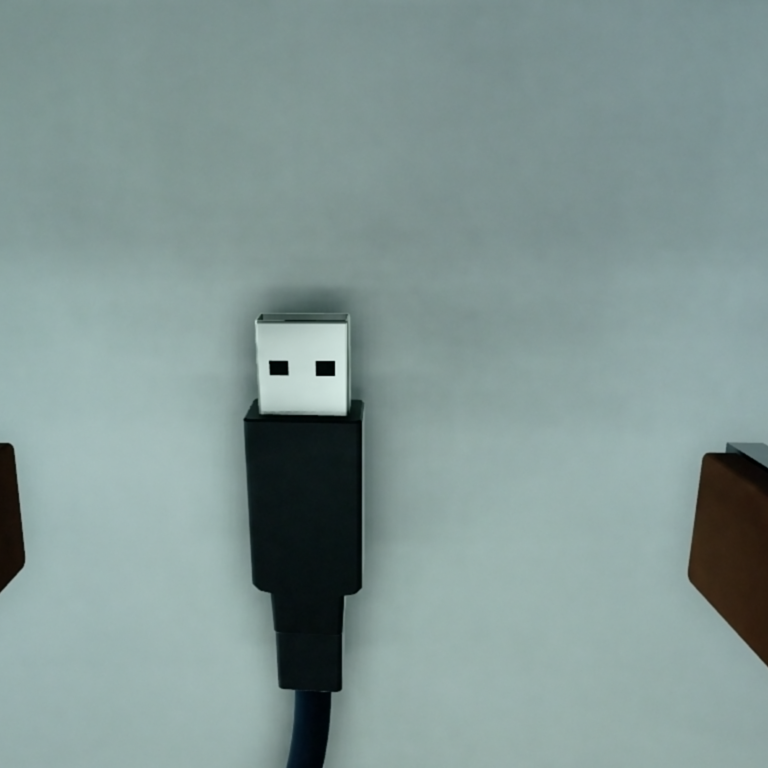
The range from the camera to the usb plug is 9.8 centimeters.
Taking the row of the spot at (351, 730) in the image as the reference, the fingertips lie above it.
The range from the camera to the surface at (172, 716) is 12.0 centimeters.
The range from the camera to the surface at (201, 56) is 9.2 centimeters.
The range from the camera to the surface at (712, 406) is 10.2 centimeters.
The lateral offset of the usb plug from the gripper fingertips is 0.9 centimeters left.
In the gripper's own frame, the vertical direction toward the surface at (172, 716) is down.
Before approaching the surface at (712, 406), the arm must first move 5.1 centimeters right and 0.6 centimeters up.
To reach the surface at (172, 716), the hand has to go left.
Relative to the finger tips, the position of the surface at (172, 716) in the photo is lower.
